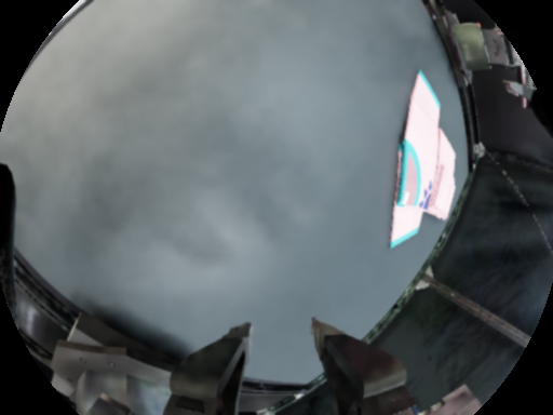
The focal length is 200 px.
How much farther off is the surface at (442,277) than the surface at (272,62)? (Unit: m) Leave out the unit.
0.228

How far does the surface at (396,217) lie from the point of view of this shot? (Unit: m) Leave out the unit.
0.260

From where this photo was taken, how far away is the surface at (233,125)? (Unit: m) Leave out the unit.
0.141

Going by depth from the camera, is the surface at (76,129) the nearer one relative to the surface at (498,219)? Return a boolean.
True

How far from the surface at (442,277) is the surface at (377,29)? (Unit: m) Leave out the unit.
0.552

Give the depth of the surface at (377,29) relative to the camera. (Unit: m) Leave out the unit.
0.163

